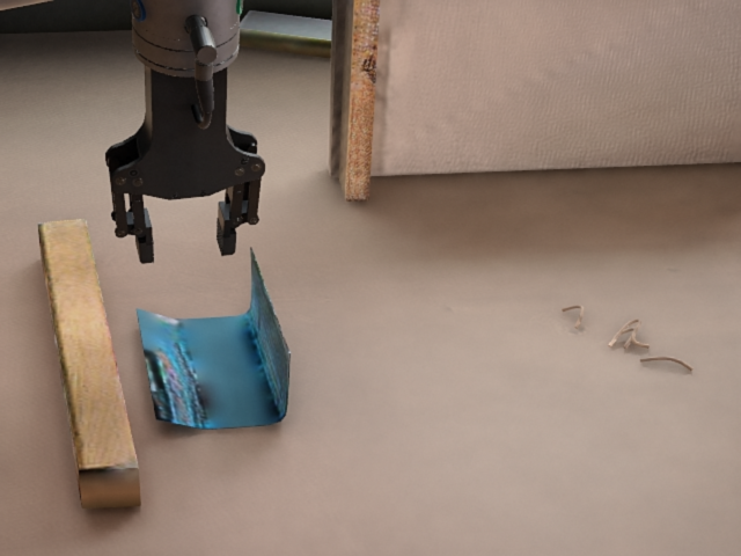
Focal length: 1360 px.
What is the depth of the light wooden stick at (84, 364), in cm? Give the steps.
Actual size: about 3.3 cm
Endpoints: (59, 369), (115, 360)
Size in pixels = sqrt((115 - 59)^2 + (369 - 360)^2) = 57 px
Distance from the camera = focal length * actual size / size in pixels = 1360 * 3.3 / 57 = 78.7 cm
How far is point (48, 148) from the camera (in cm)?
109.2
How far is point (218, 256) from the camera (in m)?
0.973
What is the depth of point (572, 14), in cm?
102.8
